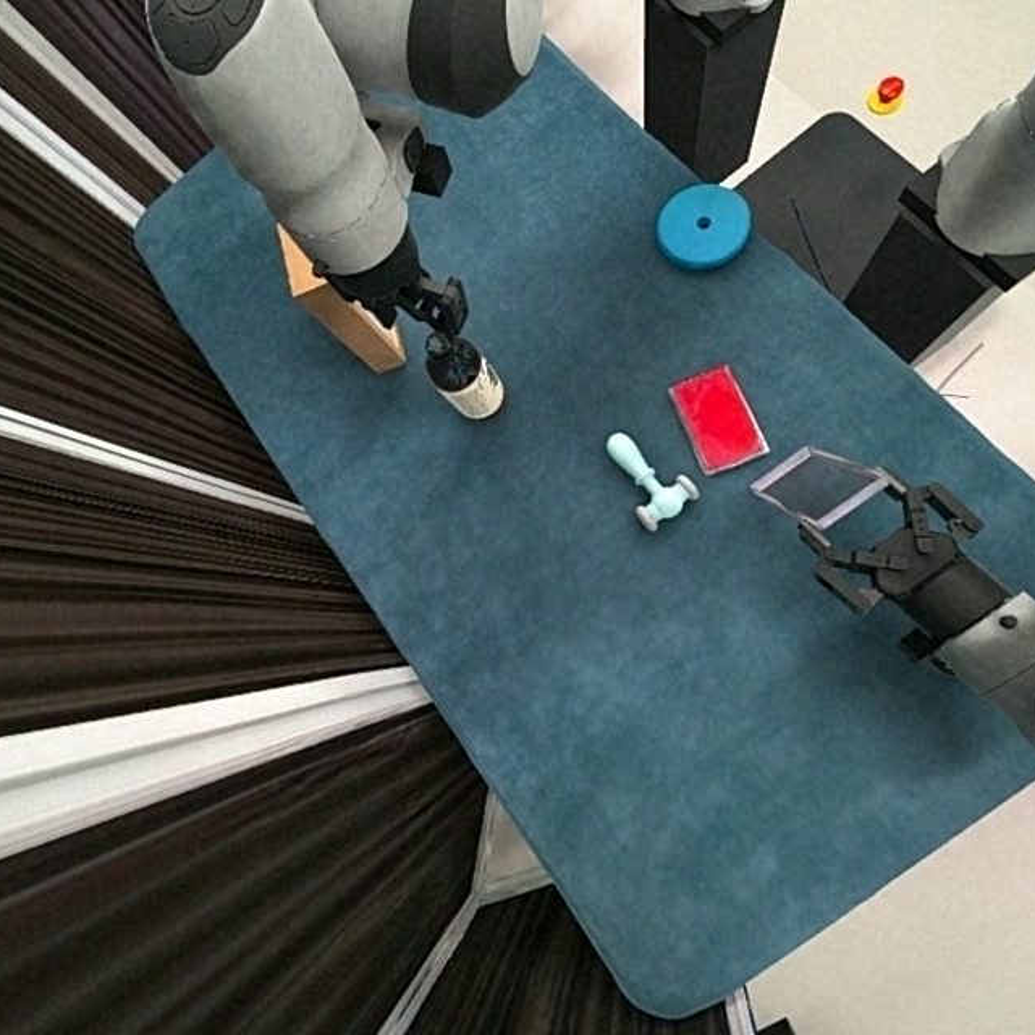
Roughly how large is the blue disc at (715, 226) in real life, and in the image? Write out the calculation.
Actual size ≈ 11.6 cm
Edges: (656, 226), (750, 226)
Size in the image = 750 - 656 = 94 px
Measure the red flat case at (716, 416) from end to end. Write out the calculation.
Actual size ≈ 12.1 cm
Edges: (698, 376), (737, 464)
Size in the image = sqrt((737 - 698)^2 + (464 - 376)^2) = 96 px
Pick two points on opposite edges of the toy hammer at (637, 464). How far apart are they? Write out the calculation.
Actual size ≈ 12.2 cm
Edges: (615, 435), (676, 514)
Size in the image = sqrt((676 - 615)^2 + (514 - 435)^2) = 100 px
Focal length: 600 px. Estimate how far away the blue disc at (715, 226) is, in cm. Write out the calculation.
Depth = focal length * actual size / size in the image = 600 * 11.6 / 94 = 74.0 cm
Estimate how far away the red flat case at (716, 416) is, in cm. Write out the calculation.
Depth = focal length * actual size / size in the image = 600 * 12.1 / 96 = 75.6 cm
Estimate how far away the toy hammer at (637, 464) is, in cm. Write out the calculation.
Depth = focal length * actual size / size in the image = 600 * 12.2 / 100 = 73.2 cm
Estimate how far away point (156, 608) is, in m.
0.52
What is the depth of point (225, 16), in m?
0.28
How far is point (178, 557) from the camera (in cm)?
66.0
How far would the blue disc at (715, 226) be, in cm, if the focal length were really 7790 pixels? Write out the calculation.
Depth = focal length * actual size / size in the image = 7790 * 11.6 / 94 = 961.3 cm
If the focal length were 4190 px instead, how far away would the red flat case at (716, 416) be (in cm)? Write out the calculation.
Depth = focal length * actual size / size in the image = 4190 * 12.1 / 96 = 528.1 cm
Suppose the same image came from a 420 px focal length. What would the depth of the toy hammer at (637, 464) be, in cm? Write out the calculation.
Depth = focal length * actual size / size in the image = 420 * 12.2 / 100 = 51.2 cm
